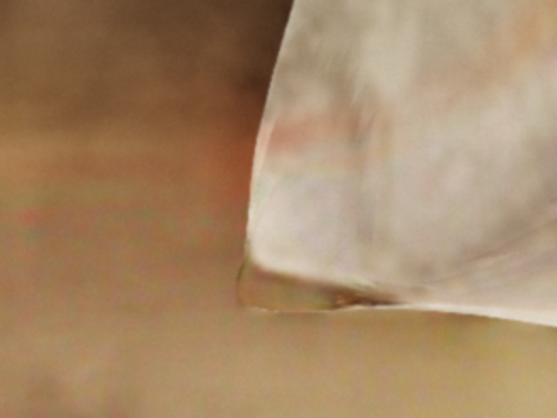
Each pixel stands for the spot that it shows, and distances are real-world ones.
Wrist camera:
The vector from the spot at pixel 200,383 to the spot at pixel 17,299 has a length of 0.037 m.
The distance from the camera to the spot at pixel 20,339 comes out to 0.167 m.
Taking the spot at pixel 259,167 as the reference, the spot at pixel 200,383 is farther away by 0.024 m.
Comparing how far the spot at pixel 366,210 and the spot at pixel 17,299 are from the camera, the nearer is the spot at pixel 366,210.
